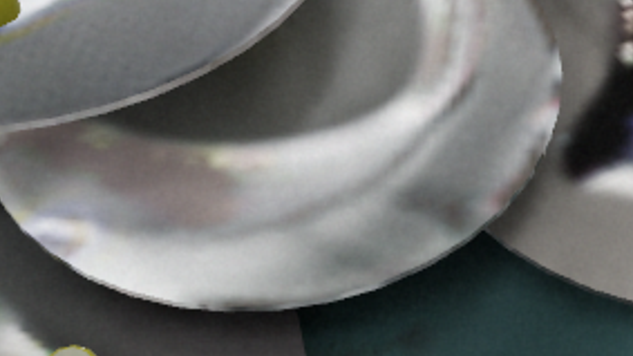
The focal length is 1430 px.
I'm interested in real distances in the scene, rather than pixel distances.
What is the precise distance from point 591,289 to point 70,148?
0.069 m

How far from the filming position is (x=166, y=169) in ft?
0.603

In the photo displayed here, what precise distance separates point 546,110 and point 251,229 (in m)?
0.041

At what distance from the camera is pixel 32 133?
0.190m

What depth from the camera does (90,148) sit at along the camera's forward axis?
7.37 inches

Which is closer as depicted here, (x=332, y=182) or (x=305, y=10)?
(x=332, y=182)

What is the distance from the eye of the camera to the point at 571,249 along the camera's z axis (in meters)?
0.180

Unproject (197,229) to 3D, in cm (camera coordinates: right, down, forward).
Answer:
(-1.5, 0.6, 17.7)

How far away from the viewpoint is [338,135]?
18.6 cm

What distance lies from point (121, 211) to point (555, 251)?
5.4 cm

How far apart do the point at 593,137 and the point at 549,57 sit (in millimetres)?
12

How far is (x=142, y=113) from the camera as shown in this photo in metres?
0.191

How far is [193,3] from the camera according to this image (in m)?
0.178

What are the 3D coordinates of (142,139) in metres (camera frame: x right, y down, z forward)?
(-0.023, -0.005, 0.188)

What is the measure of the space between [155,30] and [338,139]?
2.8cm

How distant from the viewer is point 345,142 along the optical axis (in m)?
0.185

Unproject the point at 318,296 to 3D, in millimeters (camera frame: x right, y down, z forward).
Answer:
(0, 14, 168)

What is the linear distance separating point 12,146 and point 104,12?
24mm

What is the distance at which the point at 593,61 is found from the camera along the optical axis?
0.651 ft
